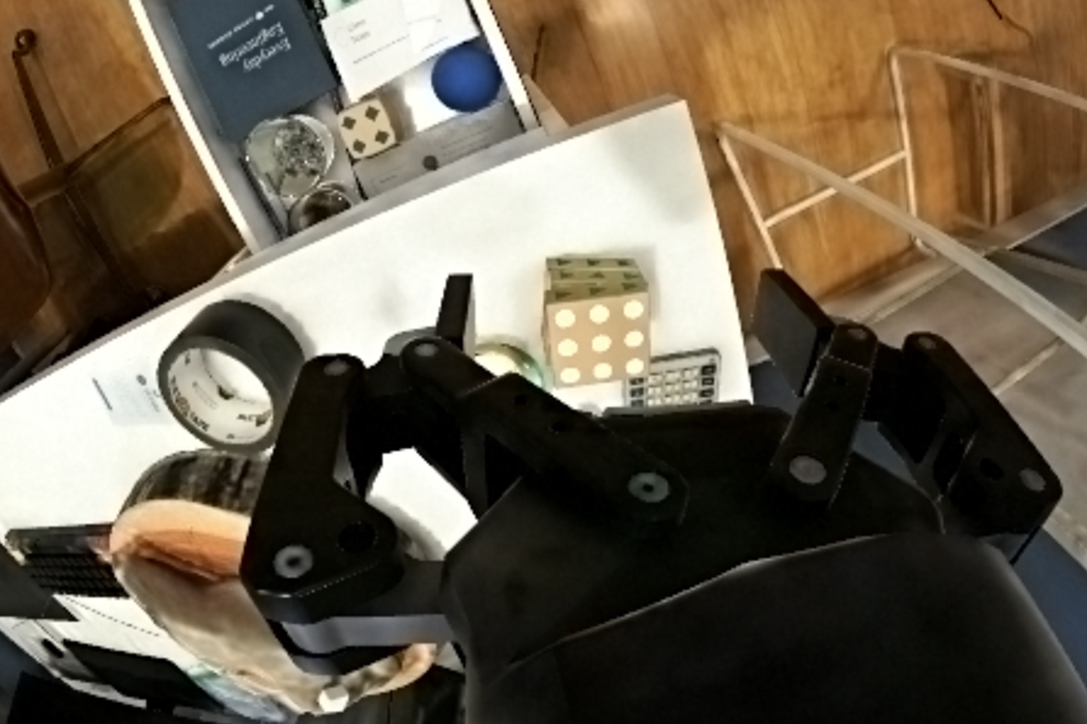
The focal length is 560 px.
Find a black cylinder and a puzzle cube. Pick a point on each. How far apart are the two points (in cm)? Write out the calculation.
Black cylinder: pixel (249, 332), depth ≈ 32.4 cm
Puzzle cube: pixel (588, 352), depth ≈ 30.6 cm
Gap in the image plane ≈ 20.8 cm
Depth gap = 32.4 - 30.6 = 1.8 cm
Distance = √(gap in the image plane² + depth gap²) = √(20.8² + 1.8²) = 20.9 cm
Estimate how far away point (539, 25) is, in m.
0.949
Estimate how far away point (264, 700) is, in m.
0.622
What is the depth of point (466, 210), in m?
0.327
